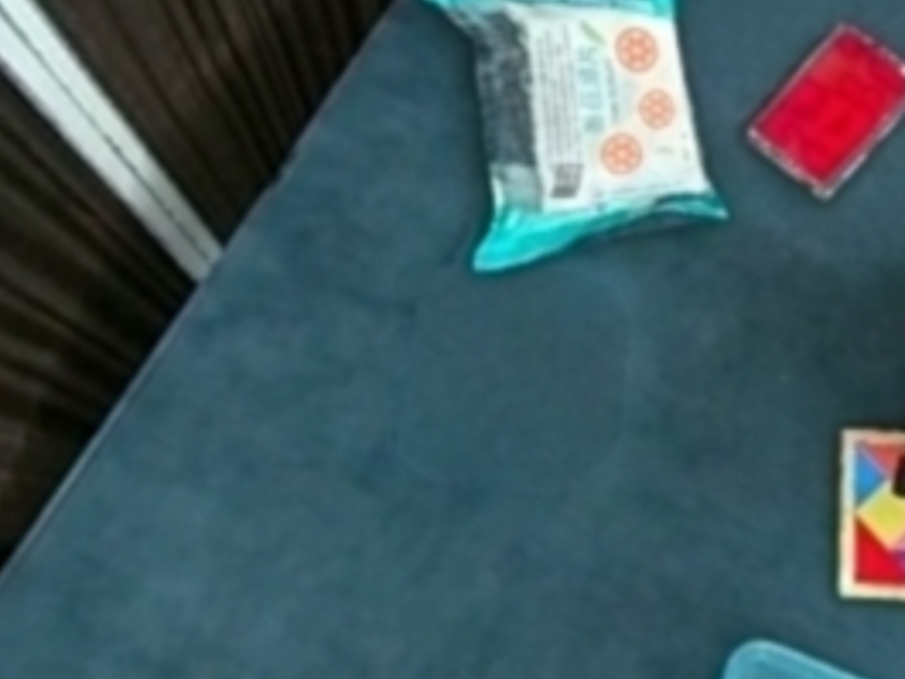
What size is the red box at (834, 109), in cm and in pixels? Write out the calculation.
Real span ≈ 12.4 cm
Edges: (785, 166), (886, 51)
Span in pixels = √((886 - 785)² + (166 - 51)²) = 153 px
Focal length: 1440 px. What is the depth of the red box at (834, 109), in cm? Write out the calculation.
Distance = focal length · real span / span in pixels = 1440 · 12.4 / 153 = 116.7 cm
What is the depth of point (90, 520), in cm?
100.7
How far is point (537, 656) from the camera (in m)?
1.010
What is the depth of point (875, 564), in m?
1.033
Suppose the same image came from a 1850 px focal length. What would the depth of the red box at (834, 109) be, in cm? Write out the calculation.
Distance = focal length · real span / span in pixels = 1850 · 12.4 / 153 = 149.9 cm
